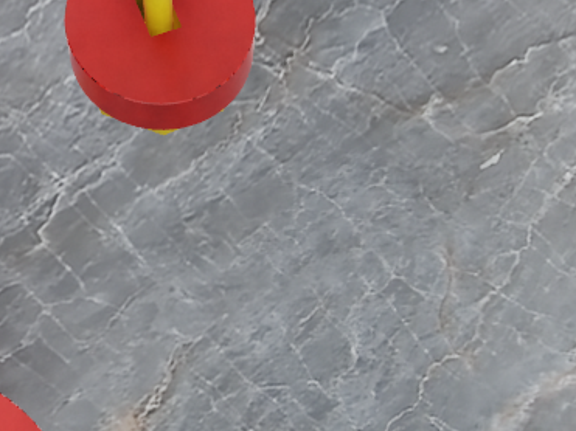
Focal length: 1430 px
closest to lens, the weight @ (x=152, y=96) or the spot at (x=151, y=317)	the weight @ (x=152, y=96)
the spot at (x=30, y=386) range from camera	46 cm
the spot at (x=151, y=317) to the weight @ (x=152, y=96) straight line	16 cm
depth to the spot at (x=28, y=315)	47 cm
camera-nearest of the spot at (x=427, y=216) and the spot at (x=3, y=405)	the spot at (x=3, y=405)
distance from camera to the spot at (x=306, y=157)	49 cm
